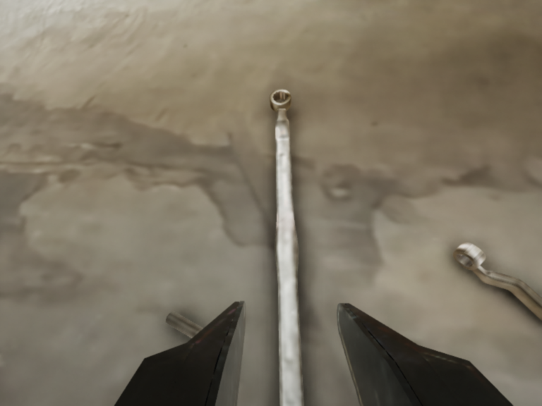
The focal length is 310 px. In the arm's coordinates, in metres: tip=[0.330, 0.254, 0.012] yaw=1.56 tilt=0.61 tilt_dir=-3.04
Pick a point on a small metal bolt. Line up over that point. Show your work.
Small metal bolt: pixel (175, 320)
Going straight down, the gripper lands at: (293, 326)
Offset right in the image ≈ -0.052 m
Offset up in the image ≈ 0.003 m
Image right, in the arm's axes = (cos(yaw), sin(yaw)) = (cos(1.56), sin(1.56)) = (0.011, 1.000)
Image up, in the arm's axes = (-sin(yaw), cos(yaw)) = (-1.000, 0.011)
Move = offset right * image right + offset up * image up = -0.052 * (0.011, 1.000) + 0.003 * (-1.000, 0.011) = (-0.004, -0.052) m
Goal = tip + move = (0.330, 0.254) + (-0.004, -0.052) = (0.326, 0.202) m
Length of the move = sqrt((-0.004)^2 + (-0.052)^2) = 0.052 m
Already lined up (within 0.02 m)? 0.052 >= 0.02, so no
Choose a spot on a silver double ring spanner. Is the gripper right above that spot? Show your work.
Silver double ring spanner: pixel (473, 253)
Going straight down, the gripper lands at: (293, 326)
Offset right in the image ≈ 0.078 m
Offset up in the image ≈ 0.029 m
Image right, in the arm's axes = (cos(yaw), sin(yaw)) = (cos(1.56), sin(1.56)) = (0.011, 1.000)
Image up, in the arm's axes = (-sin(yaw), cos(yaw)) = (-1.000, 0.011)
Move = offset right * image right + offset up * image up = 0.078 * (0.011, 1.000) + 0.029 * (-1.000, 0.011) = (-0.028, 0.078) m
Goal = tip + move = (0.330, 0.254) + (-0.028, 0.078) = (0.302, 0.332) m
Length of the move = sqrt((-0.028)^2 + 0.078^2) = 0.083 m
Lined up (within 0.02 m)? 0.083 >= 0.02, so no
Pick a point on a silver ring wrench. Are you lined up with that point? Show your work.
Silver ring wrench: pixel (287, 259)
Going straight down, the gripper lands at: (293, 326)
Offset right in the image ≈ -0.002 m
Offset up in the image ≈ 0.028 m
Image right, in the arm's axes = (cos(yaw), sin(yaw)) = (cos(1.56), sin(1.56)) = (0.011, 1.000)
Image up, in the arm's axes = (-sin(yaw), cos(yaw)) = (-1.000, 0.011)
Move = offset right * image right + offset up * image up = -0.002 * (0.011, 1.000) + 0.028 * (-1.000, 0.011) = (-0.028, -0.002) m
Goal = tip + move = (0.330, 0.254) + (-0.028, -0.002) = (0.302, 0.252) m
Length of the move = sqrt((-0.028)^2 + (-0.002)^2) = 0.028 m
Lined up (within 0.02 m)? 0.028 >= 0.02, so no
